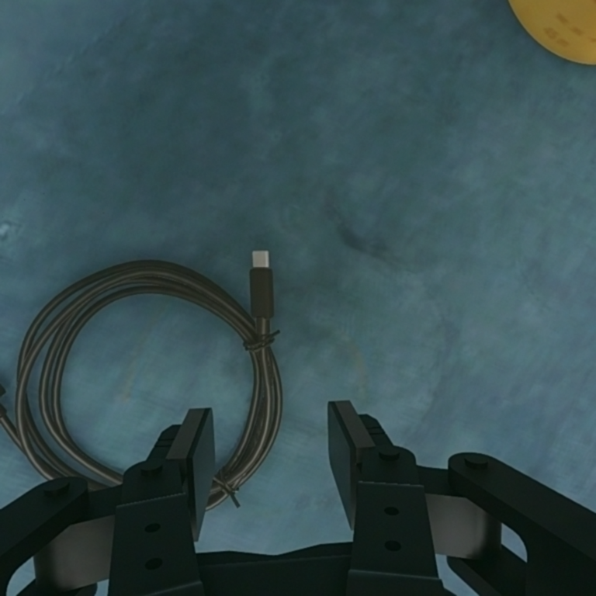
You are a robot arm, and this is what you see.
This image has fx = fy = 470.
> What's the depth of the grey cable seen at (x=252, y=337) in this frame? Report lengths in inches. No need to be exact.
8
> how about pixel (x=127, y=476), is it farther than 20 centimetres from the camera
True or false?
False.
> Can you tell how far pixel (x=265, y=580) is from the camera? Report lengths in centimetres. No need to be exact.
7
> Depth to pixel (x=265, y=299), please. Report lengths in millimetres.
193
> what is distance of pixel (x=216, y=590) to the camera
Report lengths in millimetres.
71
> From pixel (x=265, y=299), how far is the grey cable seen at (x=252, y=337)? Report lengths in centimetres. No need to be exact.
2
